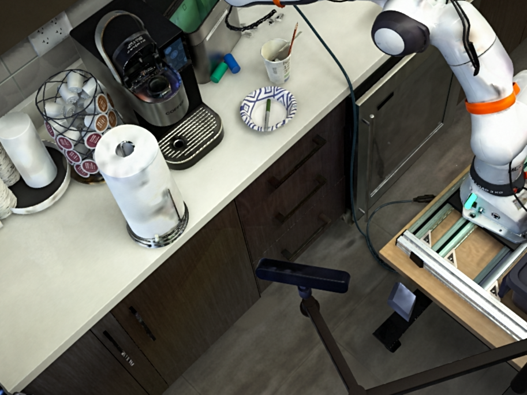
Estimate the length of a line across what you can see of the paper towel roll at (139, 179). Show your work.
Actual size ≈ 14.2 cm
Endpoints: (113, 194), (167, 165)
Size in the image = √((167 − 113)² + (194 − 165)²) = 61 px
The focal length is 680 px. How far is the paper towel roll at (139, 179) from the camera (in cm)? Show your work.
Distance = focal length × actual size ÷ size in the image = 680 × 14.2 ÷ 61 = 158.3 cm
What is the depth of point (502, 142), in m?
1.424
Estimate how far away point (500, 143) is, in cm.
142.5
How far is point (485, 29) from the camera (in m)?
1.381
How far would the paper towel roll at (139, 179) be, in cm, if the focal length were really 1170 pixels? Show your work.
Distance = focal length × actual size ÷ size in the image = 1170 × 14.2 ÷ 61 = 272.4 cm
